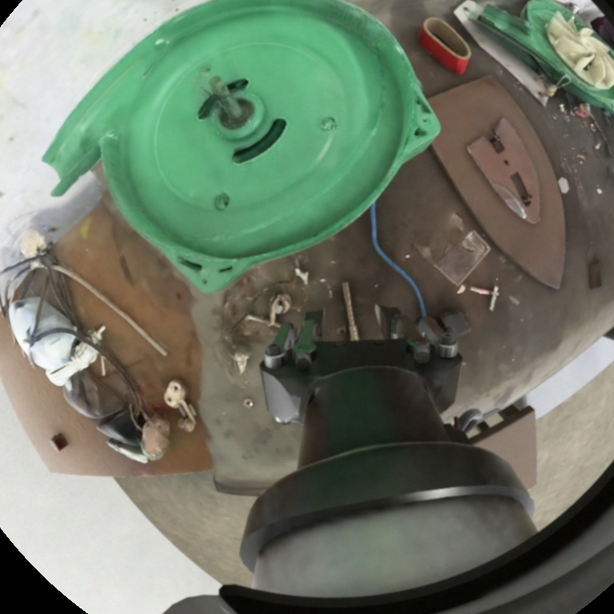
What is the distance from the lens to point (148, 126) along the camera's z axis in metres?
0.150

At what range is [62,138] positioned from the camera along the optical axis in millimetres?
139

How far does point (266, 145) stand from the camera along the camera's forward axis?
15.3 cm

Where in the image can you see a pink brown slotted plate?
(517, 157)

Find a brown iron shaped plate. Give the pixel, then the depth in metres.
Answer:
(527,249), 0.236 metres

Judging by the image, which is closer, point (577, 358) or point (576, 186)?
point (576, 186)

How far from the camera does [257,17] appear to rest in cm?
13.0

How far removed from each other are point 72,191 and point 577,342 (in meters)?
0.804

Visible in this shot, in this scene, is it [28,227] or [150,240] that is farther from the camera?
[28,227]

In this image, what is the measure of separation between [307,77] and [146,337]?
310 millimetres

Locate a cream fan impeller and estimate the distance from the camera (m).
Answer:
[568, 56], 0.148 m

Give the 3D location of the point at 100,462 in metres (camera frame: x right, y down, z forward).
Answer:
(-0.388, 0.298, 0.386)

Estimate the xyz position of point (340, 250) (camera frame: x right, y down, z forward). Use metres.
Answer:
(0.032, -0.053, 0.267)

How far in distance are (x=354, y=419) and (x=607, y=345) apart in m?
0.988

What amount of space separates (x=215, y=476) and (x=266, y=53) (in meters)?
0.464

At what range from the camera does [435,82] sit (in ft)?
0.717

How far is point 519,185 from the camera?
0.735 feet

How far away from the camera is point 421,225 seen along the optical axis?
25.3 cm

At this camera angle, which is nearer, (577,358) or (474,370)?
(474,370)

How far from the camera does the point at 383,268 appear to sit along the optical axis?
0.871 ft
